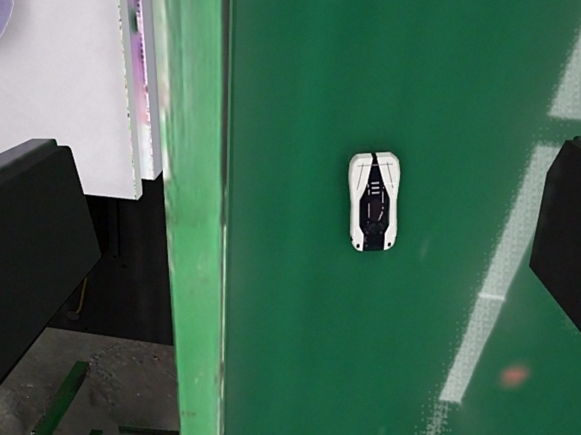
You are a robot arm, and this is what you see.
Could you tell me how far apart the surface at <302, 55> and the toy car at <380, 178> really are in m? Format: JSON
=> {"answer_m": 0.089}
Give the depth of the toy car at <380, 178> relative to the camera. Report lengths in m. Format: JSON
=> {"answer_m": 0.262}
Check whether the distance from the camera to the surface at <302, 55> exceeds 0.39 m. Format: JSON
=> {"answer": false}
From the viewpoint of this shot, is the surface at <489, 372> under 0.2 m away? Format: JSON
=> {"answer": false}
I'd like to know how much farther the surface at <355, 288> is than the surface at <47, 274> from where the camera is. Report lengths in m. Format: JSON
=> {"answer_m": 0.259}
